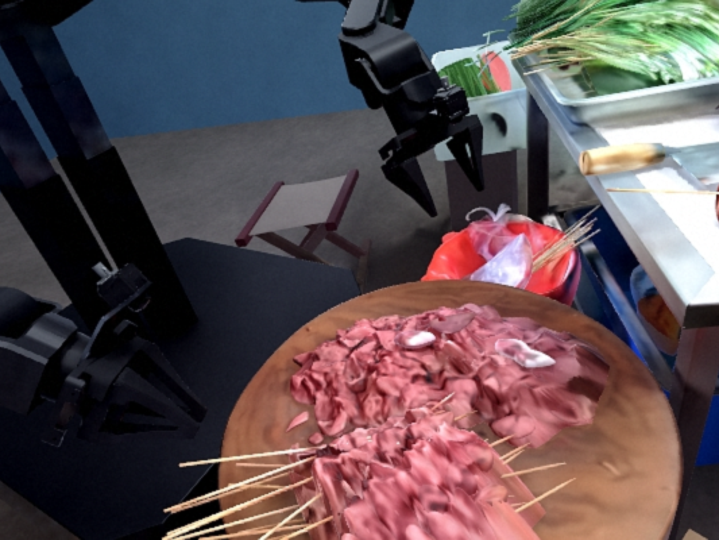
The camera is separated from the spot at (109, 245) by 90 cm.
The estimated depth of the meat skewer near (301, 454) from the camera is 51 cm.
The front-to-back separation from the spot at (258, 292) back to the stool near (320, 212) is 24 cm.
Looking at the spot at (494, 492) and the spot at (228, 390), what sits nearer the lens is the spot at (494, 492).
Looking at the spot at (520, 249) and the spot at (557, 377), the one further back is the spot at (520, 249).
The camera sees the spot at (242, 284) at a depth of 108 cm.
